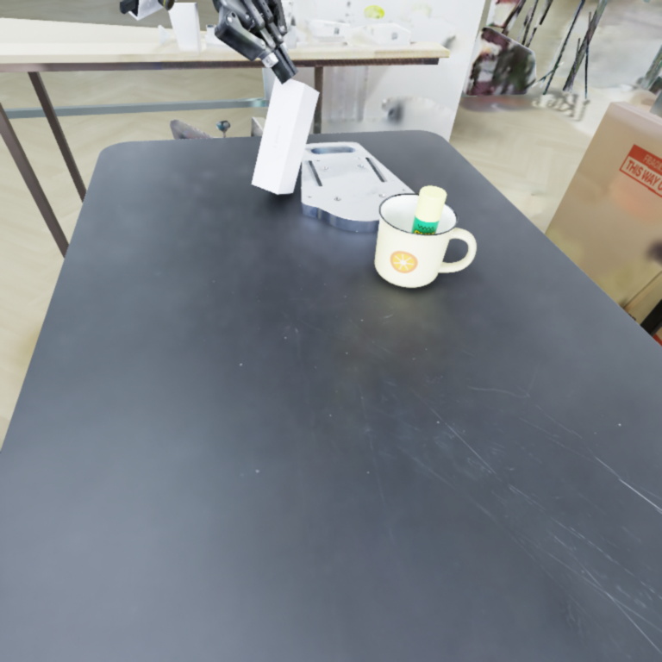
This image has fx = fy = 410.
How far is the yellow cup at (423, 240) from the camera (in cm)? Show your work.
Real size ≈ 11.9 cm
Endpoints: (377, 237), (476, 245)
Size in pixels = √((476 − 377)² + (245 − 237)²) = 99 px
Distance from the camera = focal length × real size ÷ size in pixels = 410 × 11.9 ÷ 99 = 49.3 cm
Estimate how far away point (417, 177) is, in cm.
75.4
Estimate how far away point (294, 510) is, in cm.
33.2
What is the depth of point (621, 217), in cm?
138.9
